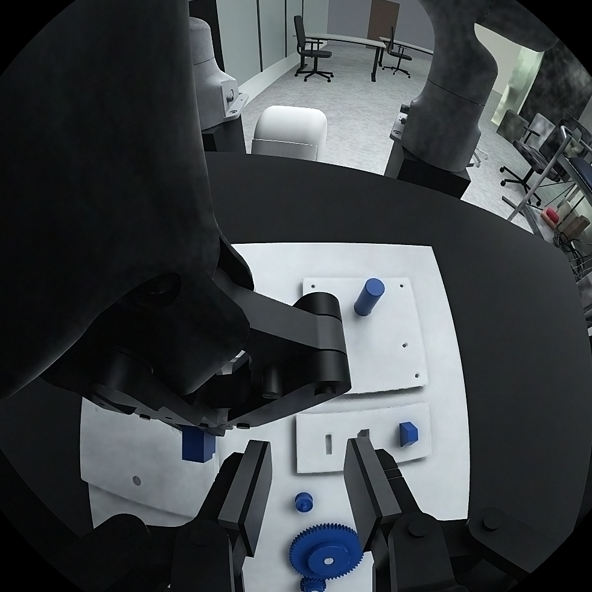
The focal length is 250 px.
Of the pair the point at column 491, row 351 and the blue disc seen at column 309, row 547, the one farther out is the point at column 491, row 351.
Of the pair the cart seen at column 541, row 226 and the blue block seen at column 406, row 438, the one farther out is the cart.
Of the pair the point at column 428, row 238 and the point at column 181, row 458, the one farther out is the point at column 428, row 238.
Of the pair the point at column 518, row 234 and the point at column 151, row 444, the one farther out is the point at column 518, row 234.
